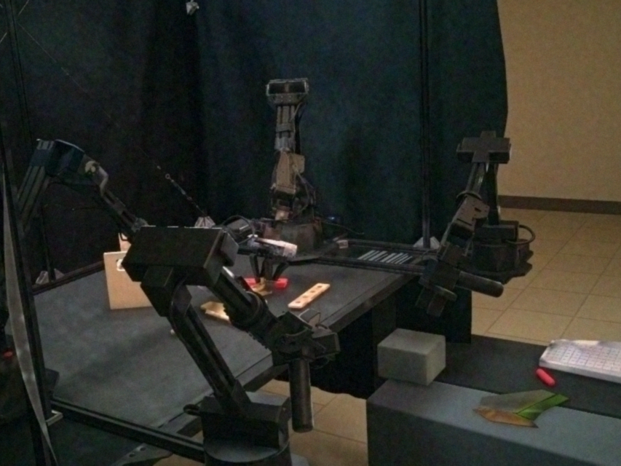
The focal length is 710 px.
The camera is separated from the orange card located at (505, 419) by 1.51 m.
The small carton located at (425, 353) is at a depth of 1.66 m.
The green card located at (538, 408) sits 1.55 m from the camera.
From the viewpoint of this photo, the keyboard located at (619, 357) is 1.73 m away.
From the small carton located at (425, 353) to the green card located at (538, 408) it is 0.27 m.
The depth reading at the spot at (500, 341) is 1.91 m.
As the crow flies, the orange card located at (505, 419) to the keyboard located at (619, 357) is 0.41 m.
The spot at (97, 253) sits 1.88 m from the camera.
